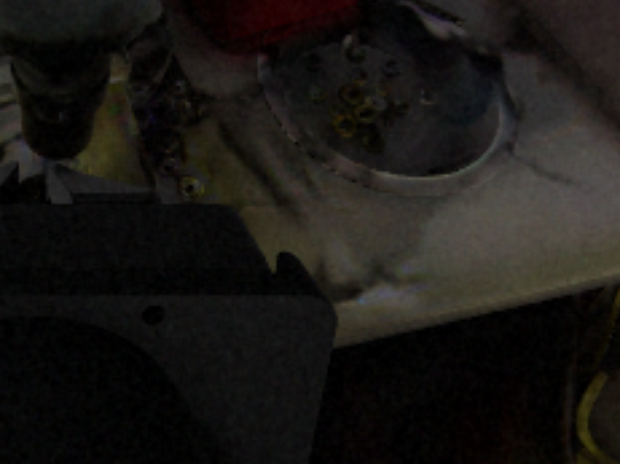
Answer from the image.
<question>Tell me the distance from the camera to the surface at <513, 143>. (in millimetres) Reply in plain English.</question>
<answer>Around 322 millimeters.</answer>
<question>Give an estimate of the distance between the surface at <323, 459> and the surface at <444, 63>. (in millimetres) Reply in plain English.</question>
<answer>744 millimeters or so.</answer>
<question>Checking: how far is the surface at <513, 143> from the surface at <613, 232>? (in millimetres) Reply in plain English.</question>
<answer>Close to 45 millimeters.</answer>
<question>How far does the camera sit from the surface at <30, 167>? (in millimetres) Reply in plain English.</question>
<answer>About 213 millimeters from the camera.</answer>
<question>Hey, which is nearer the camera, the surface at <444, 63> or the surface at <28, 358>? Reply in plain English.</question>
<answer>The surface at <28, 358> is the nearer one.</answer>
